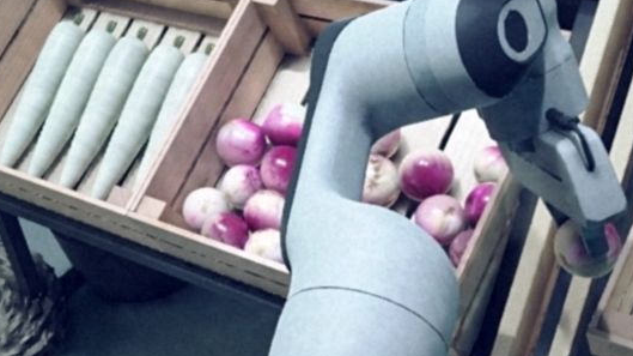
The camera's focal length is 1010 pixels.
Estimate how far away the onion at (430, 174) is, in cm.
119.0
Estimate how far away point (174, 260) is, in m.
1.366
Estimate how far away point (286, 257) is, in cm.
72.2
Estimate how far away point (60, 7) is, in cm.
165.6
